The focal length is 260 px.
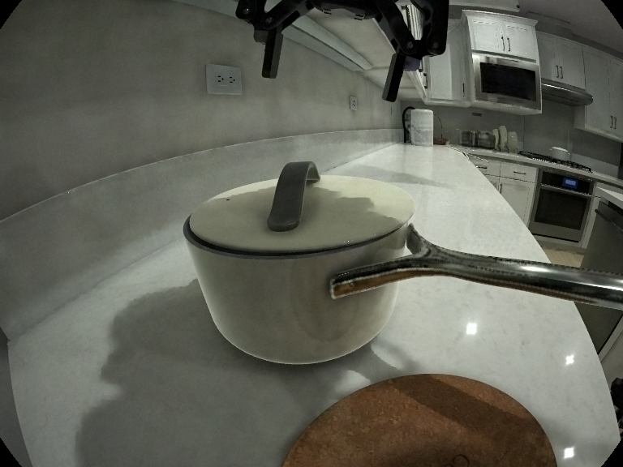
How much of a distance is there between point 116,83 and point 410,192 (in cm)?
71.5

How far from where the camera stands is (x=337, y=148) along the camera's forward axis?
1.08 meters

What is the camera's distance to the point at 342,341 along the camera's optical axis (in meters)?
0.17

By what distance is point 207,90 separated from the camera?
0.47 m

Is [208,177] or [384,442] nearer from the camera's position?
[384,442]

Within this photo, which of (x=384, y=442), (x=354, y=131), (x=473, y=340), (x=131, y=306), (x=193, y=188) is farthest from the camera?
(x=354, y=131)

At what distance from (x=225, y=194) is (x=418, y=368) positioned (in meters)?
0.25

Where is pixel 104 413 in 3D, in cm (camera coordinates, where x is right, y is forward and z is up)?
(-17.2, 12.5, -14.9)

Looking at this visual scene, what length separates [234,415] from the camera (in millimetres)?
147

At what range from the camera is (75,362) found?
16.5 centimetres

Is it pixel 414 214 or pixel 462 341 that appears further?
pixel 414 214

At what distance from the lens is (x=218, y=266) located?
150 mm

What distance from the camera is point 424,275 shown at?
14.2 cm

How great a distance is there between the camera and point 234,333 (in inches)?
7.11

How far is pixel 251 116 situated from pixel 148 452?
2.283 feet

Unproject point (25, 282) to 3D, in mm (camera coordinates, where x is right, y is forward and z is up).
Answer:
(-391, 187, -67)

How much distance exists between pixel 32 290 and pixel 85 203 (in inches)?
6.15
